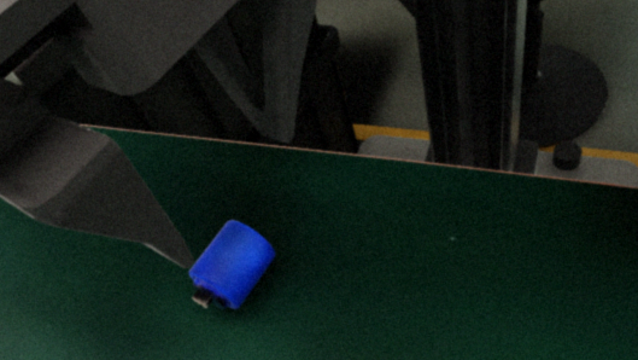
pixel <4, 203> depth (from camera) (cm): 36.0
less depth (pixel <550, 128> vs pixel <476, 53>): pixel <476, 53>
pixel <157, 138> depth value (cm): 36.2
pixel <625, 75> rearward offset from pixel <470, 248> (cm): 95.1
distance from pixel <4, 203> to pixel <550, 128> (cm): 106.3
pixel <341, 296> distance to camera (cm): 26.0
